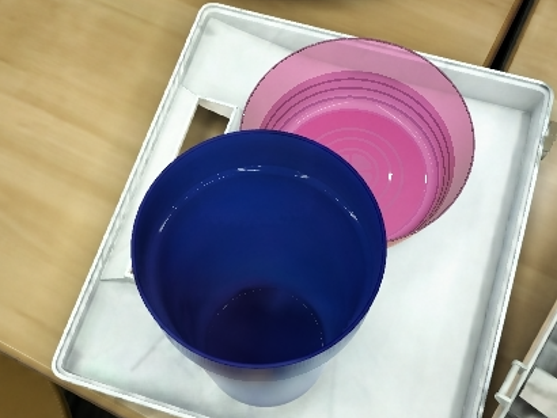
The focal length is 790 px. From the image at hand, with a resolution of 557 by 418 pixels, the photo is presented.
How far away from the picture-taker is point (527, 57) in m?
0.480

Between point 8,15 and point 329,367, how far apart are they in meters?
0.297

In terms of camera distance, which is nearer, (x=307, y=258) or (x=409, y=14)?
(x=307, y=258)

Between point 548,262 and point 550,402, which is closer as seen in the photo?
point 550,402

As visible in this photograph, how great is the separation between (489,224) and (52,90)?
0.268 meters

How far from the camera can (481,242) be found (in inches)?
16.99

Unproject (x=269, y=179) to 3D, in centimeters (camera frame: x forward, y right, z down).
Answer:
(31.7, -0.4, -1.2)

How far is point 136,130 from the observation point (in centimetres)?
46.7

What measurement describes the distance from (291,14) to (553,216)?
0.199m

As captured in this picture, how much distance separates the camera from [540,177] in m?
0.449

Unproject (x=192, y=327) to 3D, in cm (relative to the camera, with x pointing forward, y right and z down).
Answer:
(36.8, -4.0, 5.6)

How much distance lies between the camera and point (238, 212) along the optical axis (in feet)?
1.111

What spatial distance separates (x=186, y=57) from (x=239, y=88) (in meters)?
0.035

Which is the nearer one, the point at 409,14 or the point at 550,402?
the point at 550,402

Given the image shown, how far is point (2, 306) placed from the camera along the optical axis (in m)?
0.426

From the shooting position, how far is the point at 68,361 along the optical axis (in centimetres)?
39.2

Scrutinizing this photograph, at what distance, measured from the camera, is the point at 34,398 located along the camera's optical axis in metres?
0.730
